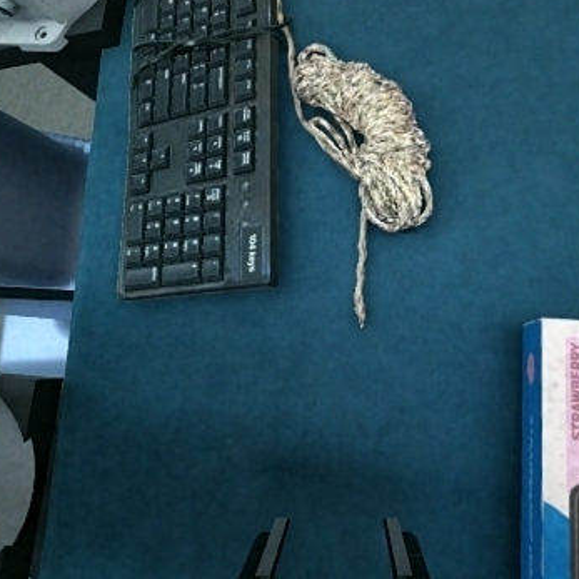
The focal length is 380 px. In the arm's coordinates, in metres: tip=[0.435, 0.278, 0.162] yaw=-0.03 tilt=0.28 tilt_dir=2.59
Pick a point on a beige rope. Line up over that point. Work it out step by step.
Beige rope: pixel (359, 281)
Going straight down, the gripper lands at: (375, 476)
Offset right in the image ~ -0.008 m
Offset up in the image ~ 0.132 m
Image right, in the arm's axes = (cos(yaw), sin(yaw)) = (cos(-0.03), sin(-0.03)) = (1.000, -0.030)
Image up, in the arm's axes = (-sin(yaw), cos(yaw)) = (0.030, 1.000)
Move = offset right * image right + offset up * image up = -0.008 * (1.000, -0.030) + 0.132 * (0.030, 1.000) = (-0.004, 0.132) m
New position = tip + move = (0.435, 0.278) + (-0.004, 0.132) = (0.431, 0.410) m
Length of the move = sqrt((-0.004)**2 + 0.132**2) = 0.132 m
Lined up already (within 0.02 m)? 0.132 >= 0.02, so no
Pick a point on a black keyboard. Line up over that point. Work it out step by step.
Black keyboard: pixel (207, 67)
Going straight down, the gripper lands at: (375, 476)
Offset right in the image ~ -0.136 m
Offset up in the image ~ 0.321 m
Image right, in the arm's axes = (cos(yaw), sin(yaw)) = (cos(-0.03), sin(-0.03)) = (1.000, -0.030)
Image up, in the arm's axes = (-sin(yaw), cos(yaw)) = (0.030, 1.000)
Move = offset right * image right + offset up * image up = -0.136 * (1.000, -0.030) + 0.321 * (0.030, 1.000) = (-0.126, 0.325) m
New position = tip + move = (0.435, 0.278) + (-0.126, 0.325) = (0.309, 0.603) m
Length of the move = sqrt((-0.126)**2 + 0.325**2) = 0.349 m
Lined up already (within 0.02 m)? 0.349 >= 0.02, so no
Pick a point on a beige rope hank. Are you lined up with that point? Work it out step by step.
Beige rope hank: pixel (397, 201)
Going straight down, the gripper lands at: (375, 476)
Offset right in the image ~ 0.024 m
Offset up in the image ~ 0.181 m
Image right, in the arm's axes = (cos(yaw), sin(yaw)) = (cos(-0.03), sin(-0.03)) = (1.000, -0.030)
Image up, in the arm's axes = (-sin(yaw), cos(yaw)) = (0.030, 1.000)
Move = offset right * image right + offset up * image up = 0.024 * (1.000, -0.030) + 0.181 * (0.030, 1.000) = (0.029, 0.180) m
New position = tip + move = (0.435, 0.278) + (0.029, 0.180) = (0.464, 0.458) m
Length of the move = sqrt(0.029**2 + 0.180**2) = 0.182 m
Lined up (within 0.02 m)? 0.182 >= 0.02, so no
